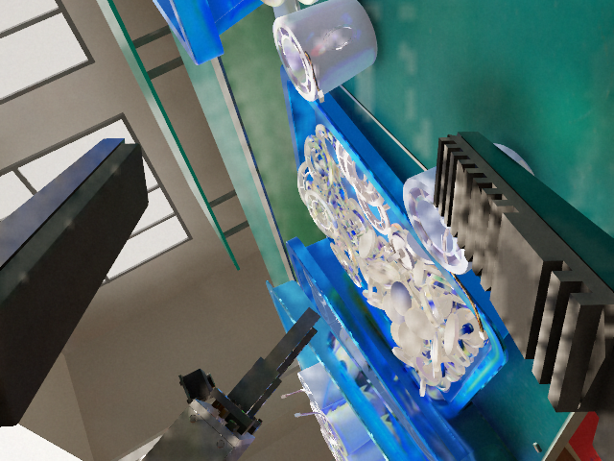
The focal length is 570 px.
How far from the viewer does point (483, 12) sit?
0.269 m

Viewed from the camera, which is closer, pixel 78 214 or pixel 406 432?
pixel 78 214

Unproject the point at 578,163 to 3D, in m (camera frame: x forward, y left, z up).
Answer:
(0.261, -0.125, 0.031)

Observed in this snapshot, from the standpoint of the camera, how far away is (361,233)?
594 mm

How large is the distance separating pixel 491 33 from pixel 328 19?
0.424 feet

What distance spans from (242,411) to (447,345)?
6.47 inches

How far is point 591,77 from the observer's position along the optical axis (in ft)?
0.749

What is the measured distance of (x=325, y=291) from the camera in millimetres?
652

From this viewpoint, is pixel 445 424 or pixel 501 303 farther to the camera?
pixel 445 424

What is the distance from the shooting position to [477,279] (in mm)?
416

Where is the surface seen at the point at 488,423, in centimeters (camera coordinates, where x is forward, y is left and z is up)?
(57.5, -18.4, -19.5)

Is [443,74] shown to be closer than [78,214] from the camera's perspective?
No

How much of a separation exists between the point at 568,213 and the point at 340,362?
577 mm

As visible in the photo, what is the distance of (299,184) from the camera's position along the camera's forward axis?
64.2cm

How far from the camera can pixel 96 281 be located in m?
0.074

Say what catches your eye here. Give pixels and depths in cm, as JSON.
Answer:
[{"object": "white disc", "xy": [397, 245], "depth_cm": 47.8}, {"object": "white fan housing", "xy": [312, 50], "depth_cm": 36.3}]

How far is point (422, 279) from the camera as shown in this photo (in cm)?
46.3

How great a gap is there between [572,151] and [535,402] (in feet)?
0.835
